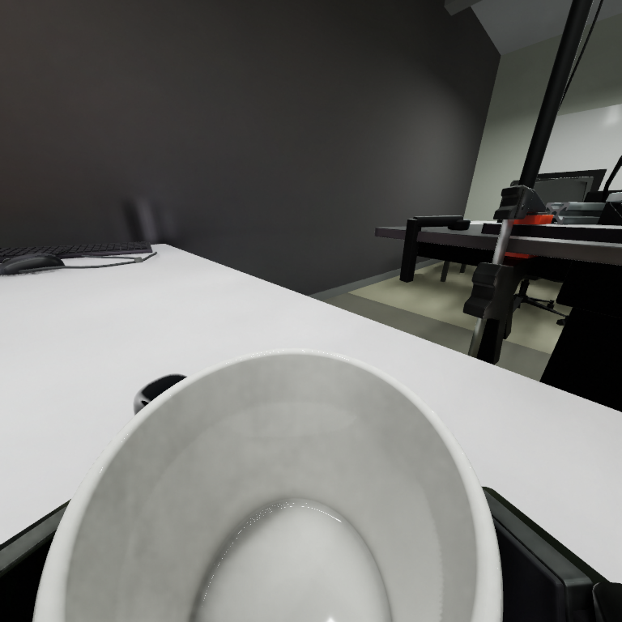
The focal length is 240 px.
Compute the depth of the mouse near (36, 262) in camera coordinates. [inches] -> 23.3 in
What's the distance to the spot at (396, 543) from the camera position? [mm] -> 86 mm
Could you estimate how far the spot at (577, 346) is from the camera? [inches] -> 11.1 in
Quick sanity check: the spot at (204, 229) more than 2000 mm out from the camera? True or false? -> False
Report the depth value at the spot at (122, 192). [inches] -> 49.6 in
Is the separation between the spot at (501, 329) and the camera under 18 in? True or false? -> True
